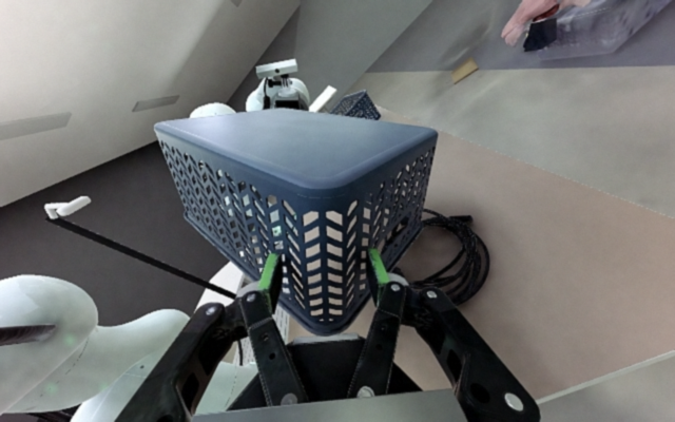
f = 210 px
The range from the camera to the black coiled cable near x=457, y=298 is 11.3 in.
Taking depth into account, point x=438, y=154 and the blue-grey plastic basket near x=255, y=147 are 18.7 in apart.
Point x=429, y=338 and the black coiled cable near x=457, y=298 sit about 8.5 in from each other.
